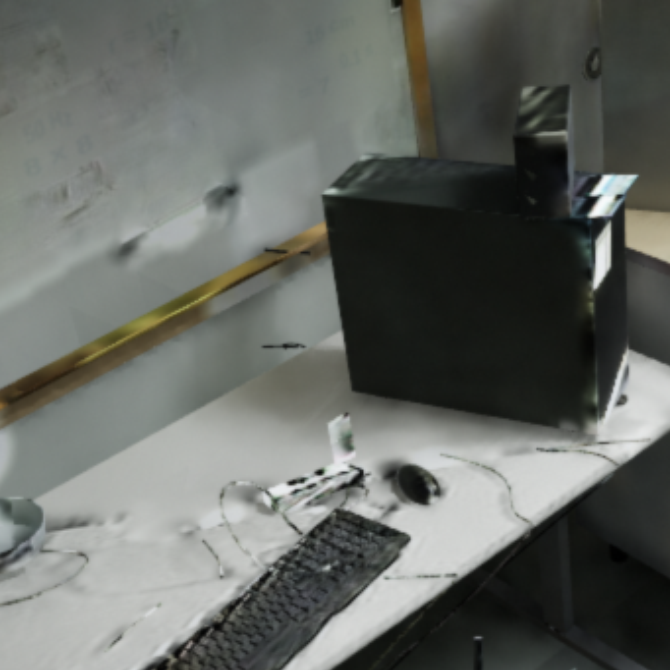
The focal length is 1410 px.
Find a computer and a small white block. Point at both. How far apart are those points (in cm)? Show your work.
Computer: at (492, 305), depth ≈ 241.1 cm
Small white block: at (340, 437), depth ≈ 235.7 cm
Offset in the image plane ≈ 34.3 cm
Depth offset = 241.1 - 235.7 = 5.4 cm
Straight-line distance = sqrt(offset in the image plane^2 + depth offset^2) = sqrt(34.3^2 + 5.4^2) = 34.7 cm
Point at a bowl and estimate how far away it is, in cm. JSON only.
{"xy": [14, 531], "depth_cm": 247.0}
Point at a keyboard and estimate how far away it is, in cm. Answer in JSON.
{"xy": [260, 651], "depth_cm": 212.1}
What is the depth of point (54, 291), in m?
2.48
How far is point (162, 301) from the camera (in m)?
2.64
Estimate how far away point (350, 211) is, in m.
2.45
